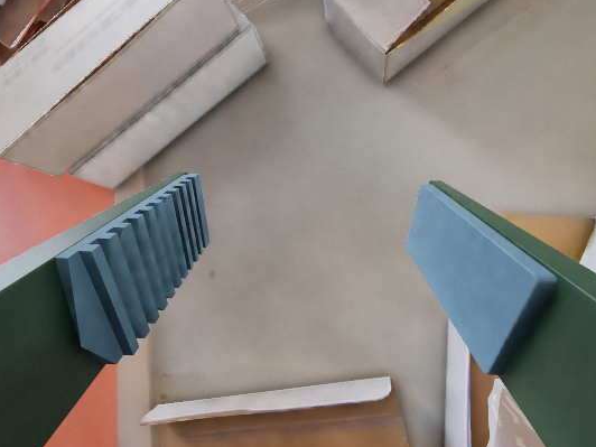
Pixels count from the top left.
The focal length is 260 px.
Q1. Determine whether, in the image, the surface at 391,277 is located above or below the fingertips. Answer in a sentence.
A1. In the image, the surface at 391,277 is below the fingertips.

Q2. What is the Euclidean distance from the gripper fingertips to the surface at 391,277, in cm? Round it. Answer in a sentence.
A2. I'd put it at 16 centimeters.

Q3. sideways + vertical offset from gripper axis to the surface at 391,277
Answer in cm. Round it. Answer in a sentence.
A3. The alignment correction needed for the surface at 391,277 in the tool frame is 7 centimeters right and 10 centimeters down.

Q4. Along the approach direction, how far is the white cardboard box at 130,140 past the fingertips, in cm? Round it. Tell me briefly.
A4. Looks like 18 centimeters.

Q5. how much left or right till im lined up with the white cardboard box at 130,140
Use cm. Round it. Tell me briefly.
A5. For the white cardboard box at 130,140: 17 centimeters left.

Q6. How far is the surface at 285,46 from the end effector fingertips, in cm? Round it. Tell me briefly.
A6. Around 26 centimeters to the surface at 285,46.

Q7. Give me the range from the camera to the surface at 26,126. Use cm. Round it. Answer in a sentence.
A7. That's 20 centimeters.

